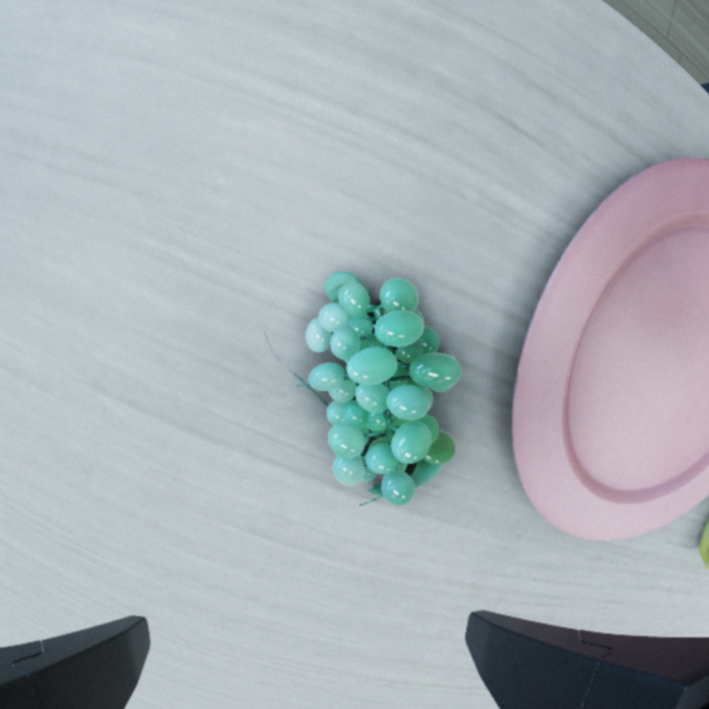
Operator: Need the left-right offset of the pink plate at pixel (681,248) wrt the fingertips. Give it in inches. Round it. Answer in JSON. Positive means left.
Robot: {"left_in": -8}
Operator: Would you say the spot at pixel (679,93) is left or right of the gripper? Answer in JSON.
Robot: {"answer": "right"}
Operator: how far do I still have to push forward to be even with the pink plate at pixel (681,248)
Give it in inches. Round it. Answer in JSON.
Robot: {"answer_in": 3}
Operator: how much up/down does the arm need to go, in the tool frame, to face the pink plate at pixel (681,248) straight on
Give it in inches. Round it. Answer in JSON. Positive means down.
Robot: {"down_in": -5}
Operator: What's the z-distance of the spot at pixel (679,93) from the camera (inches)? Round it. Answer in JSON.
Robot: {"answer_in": 7}
